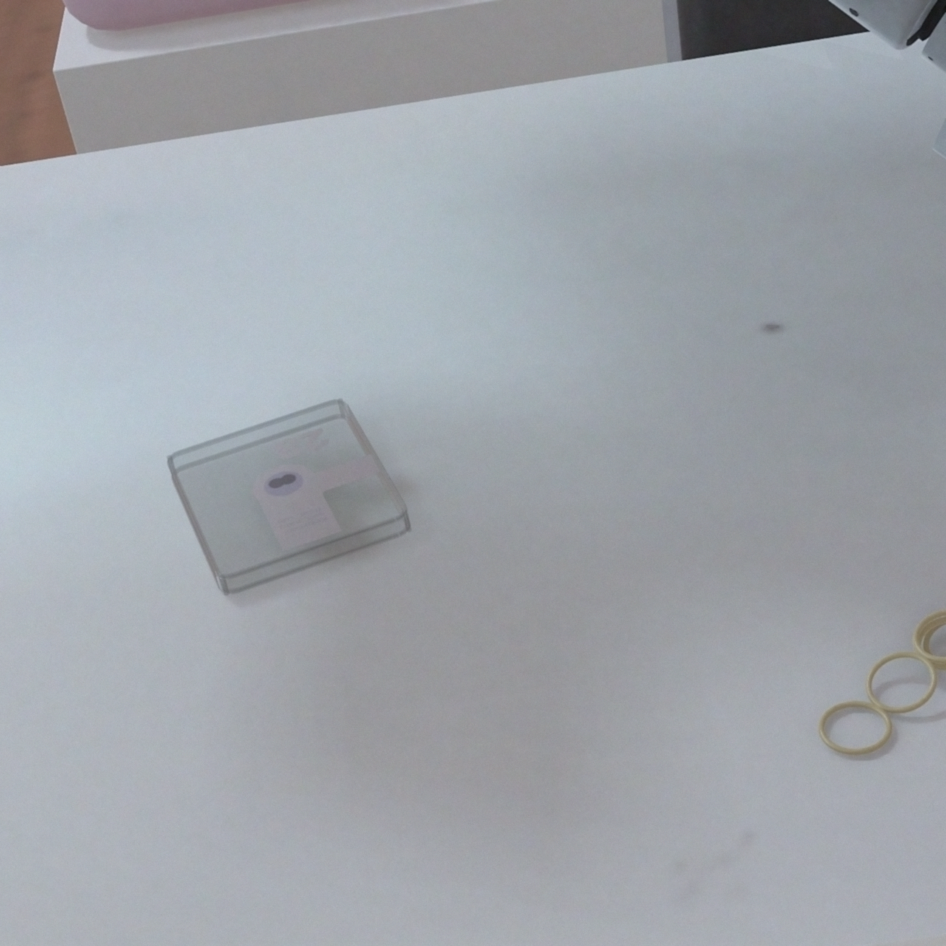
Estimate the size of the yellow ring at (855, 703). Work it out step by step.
Actual size ≈ 2.0 cm
Edge pixels: (818, 727), (892, 727)
Size in pixels = 892 − 818 = 74 px
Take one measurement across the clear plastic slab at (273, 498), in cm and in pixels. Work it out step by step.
Actual size ≈ 6.6 cm
Edge pixels: (192, 527), (381, 461)
Size in pixels = √((381 − 192)² + (527 − 461)²) = 200 px
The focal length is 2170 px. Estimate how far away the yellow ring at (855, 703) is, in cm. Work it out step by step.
Distance from the camera = focal length × actual size / size in pixels = 2170 × 2.0 / 74 = 58.6 cm
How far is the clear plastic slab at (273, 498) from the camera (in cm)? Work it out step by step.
Distance from the camera = focal length × actual size / size in pixels = 2170 × 6.6 / 200 = 71.6 cm
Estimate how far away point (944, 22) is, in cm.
63.3
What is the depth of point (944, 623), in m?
0.633
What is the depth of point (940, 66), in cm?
64.7
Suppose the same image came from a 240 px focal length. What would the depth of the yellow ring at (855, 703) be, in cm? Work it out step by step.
Distance from the camera = focal length × actual size / size in pixels = 240 × 2.0 / 74 = 6.5 cm
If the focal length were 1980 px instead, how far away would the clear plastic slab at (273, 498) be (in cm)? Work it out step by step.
Distance from the camera = focal length × actual size / size in pixels = 1980 × 6.6 / 200 = 65.3 cm
